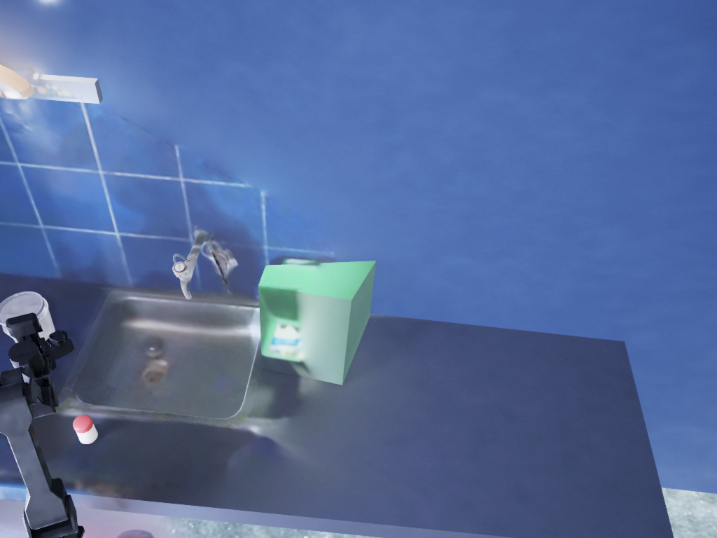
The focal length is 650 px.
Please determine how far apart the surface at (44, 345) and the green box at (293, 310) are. 0.57 metres
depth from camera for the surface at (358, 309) 1.69 metres
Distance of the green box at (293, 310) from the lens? 1.62 metres
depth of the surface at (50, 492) 1.25 metres
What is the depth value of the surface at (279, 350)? 1.67 metres
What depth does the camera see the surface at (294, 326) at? 1.64 metres
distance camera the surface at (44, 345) 1.49 metres
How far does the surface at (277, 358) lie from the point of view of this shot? 1.68 metres
